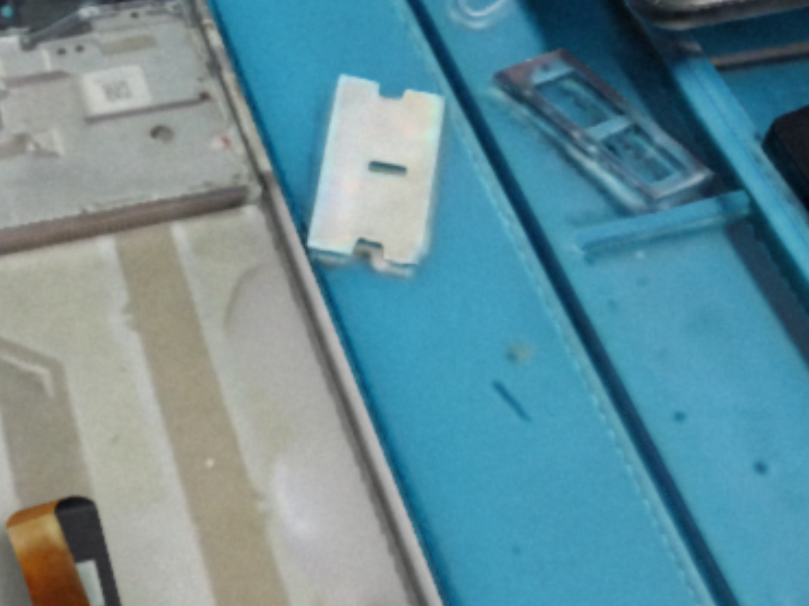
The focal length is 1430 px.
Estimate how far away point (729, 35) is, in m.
0.272
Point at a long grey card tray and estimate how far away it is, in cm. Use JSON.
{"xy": [530, 75], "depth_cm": 25.8}
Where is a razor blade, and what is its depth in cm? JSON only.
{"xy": [387, 199], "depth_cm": 24.0}
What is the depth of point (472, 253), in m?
0.239
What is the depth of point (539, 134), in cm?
25.5
